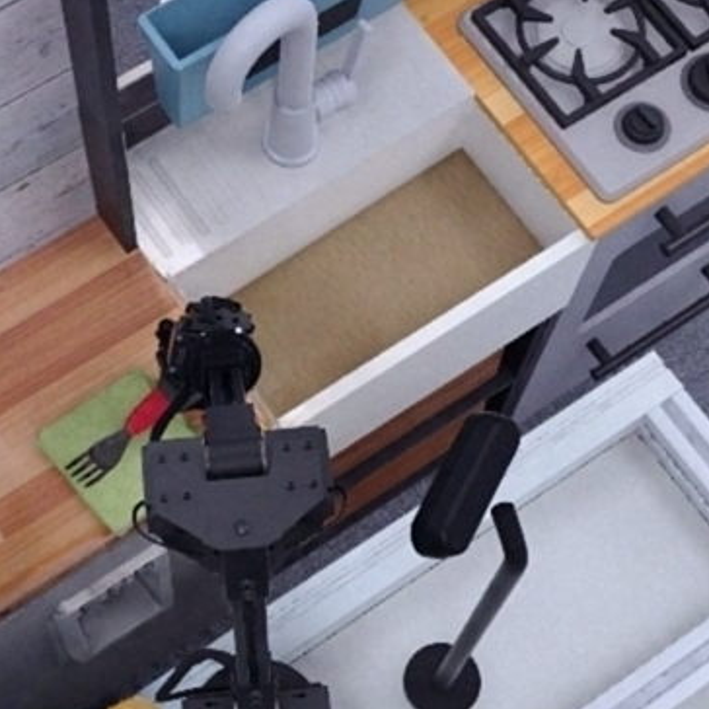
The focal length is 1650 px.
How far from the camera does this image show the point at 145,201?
53.99 inches

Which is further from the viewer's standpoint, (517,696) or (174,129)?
(174,129)

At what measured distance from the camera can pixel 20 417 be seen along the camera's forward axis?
1.29m

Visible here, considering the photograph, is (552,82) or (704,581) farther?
(552,82)

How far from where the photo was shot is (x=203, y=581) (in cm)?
156.0

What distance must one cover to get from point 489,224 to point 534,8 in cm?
19.1

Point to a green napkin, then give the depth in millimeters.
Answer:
(125, 489), 1265 millimeters

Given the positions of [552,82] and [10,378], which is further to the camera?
[552,82]

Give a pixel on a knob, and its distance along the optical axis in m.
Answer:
[706,78], 1.428 m

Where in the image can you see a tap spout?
(285, 20)

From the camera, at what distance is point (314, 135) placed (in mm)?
1381

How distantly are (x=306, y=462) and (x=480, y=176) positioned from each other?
67.5 cm

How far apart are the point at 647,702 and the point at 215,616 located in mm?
592

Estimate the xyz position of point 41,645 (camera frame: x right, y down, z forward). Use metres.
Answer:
(-0.267, 0.249, 1.392)

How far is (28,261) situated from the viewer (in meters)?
1.34

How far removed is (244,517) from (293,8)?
0.47 m

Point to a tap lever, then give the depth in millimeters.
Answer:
(359, 47), 1328 millimeters

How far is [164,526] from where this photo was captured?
2.887 ft

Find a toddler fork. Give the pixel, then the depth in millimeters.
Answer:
(154, 400), 1284 millimeters

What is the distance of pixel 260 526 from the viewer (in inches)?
33.90

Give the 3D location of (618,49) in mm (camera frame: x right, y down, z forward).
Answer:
(226, -261, 1441)

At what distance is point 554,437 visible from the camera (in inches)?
52.18
